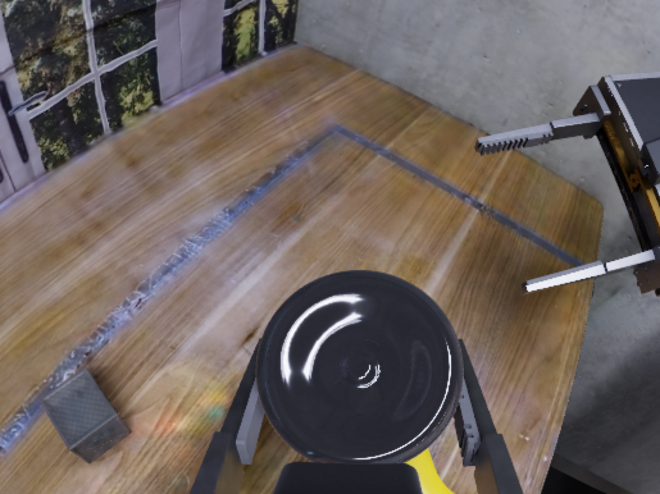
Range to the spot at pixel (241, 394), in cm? 14.3cm
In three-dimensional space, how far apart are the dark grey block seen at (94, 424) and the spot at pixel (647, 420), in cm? 132.9cm
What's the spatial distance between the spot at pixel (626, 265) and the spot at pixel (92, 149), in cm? 66.2cm
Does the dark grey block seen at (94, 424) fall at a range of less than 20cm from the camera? No
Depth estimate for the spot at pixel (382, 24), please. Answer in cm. 79.5cm
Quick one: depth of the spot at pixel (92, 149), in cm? 58.5cm
